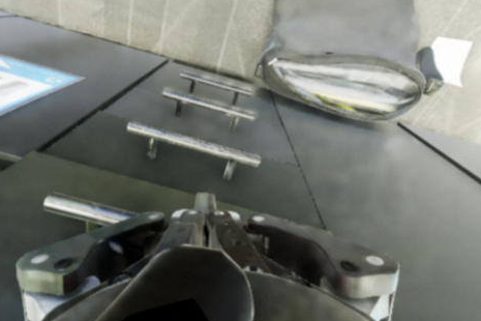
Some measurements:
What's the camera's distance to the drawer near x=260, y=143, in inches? Its depth is about 16.3 in.
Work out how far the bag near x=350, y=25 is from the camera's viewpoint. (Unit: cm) Maybe 67.6 cm.
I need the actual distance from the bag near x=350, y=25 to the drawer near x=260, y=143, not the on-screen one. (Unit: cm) 52.1 cm
